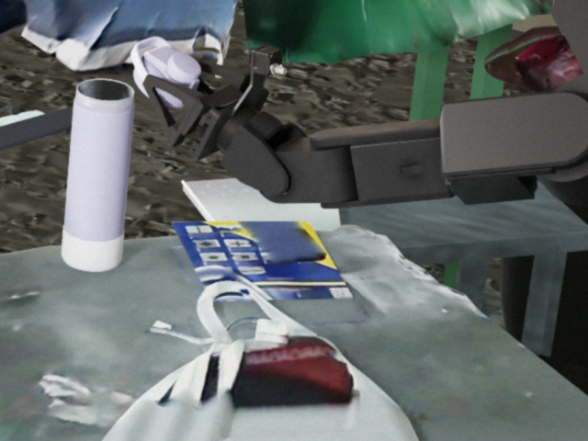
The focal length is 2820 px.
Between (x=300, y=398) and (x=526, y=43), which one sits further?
(x=526, y=43)

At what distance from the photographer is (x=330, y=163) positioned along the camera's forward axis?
2953 mm

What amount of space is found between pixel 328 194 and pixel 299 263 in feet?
0.964

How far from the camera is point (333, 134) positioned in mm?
2962

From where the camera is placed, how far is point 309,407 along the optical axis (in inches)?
114.71

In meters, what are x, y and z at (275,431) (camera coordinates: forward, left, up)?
(2.860, 0.019, -0.214)

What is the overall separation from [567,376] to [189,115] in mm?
982

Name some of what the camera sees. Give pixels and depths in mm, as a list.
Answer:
- white drawstring bag (266, 372): 2974 mm
- lavender water bottle (89, 240): 3151 mm
- lavender bottle lid (157, 63): 3043 mm

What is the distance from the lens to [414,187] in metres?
2.933

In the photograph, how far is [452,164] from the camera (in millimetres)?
2872

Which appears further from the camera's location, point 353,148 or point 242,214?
point 242,214

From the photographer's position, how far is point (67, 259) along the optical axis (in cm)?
317.3

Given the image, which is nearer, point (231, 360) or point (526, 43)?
point (231, 360)

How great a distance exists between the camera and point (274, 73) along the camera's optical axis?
2.979 m

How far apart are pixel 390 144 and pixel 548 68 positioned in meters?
1.049

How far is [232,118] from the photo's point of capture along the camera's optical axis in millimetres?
3009

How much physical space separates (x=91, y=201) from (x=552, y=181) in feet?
1.835

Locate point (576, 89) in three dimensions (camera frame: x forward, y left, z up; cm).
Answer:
(287.3, -28.7, 13.3)
